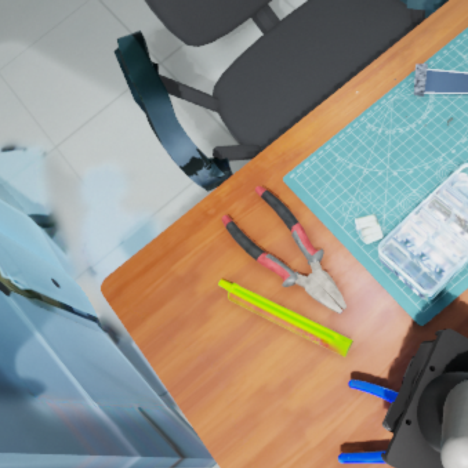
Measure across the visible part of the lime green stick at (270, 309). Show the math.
True span ≈ 15.4 cm
Endpoints: (218, 284), (349, 349)
Span in the image = √((349 - 218)² + (349 - 284)²) = 146 px
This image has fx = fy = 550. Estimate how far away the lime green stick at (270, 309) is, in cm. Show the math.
Depth = focal length × true span / span in the image = 550 × 15.4 / 146 = 58.0 cm
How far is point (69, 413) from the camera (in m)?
0.797
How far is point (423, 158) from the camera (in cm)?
57.9
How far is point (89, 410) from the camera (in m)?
0.866
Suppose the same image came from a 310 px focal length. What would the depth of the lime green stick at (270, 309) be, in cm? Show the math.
Depth = focal length × true span / span in the image = 310 × 15.4 / 146 = 32.7 cm
